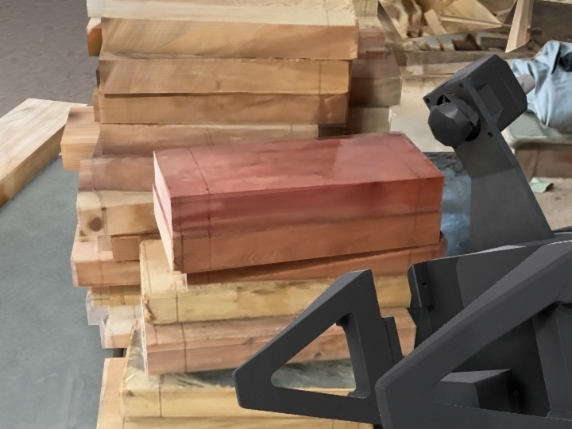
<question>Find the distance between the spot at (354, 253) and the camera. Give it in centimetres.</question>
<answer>About 56.3cm.</answer>
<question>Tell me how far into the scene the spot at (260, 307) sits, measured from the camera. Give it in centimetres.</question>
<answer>About 56.5cm.</answer>
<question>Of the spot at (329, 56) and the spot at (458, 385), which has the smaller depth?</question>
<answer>The spot at (458, 385).</answer>
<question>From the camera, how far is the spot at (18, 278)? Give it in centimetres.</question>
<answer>About 78.2cm.</answer>
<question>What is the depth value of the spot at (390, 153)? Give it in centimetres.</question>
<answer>About 57.9cm.</answer>
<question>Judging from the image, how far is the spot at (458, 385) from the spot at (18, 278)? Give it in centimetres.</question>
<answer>About 55.2cm.</answer>
